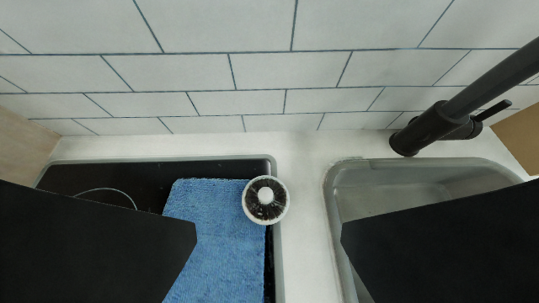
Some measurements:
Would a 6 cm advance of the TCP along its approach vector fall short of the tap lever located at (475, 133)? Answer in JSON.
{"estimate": true}

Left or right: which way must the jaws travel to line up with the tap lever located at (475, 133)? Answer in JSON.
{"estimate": "right"}

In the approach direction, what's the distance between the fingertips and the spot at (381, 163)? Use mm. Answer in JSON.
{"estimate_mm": 121}

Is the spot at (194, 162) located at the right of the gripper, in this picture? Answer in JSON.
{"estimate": false}

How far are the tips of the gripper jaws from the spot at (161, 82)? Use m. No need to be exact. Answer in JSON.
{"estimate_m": 0.16}

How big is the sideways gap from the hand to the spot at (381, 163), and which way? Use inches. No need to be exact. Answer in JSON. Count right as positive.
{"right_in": 5}

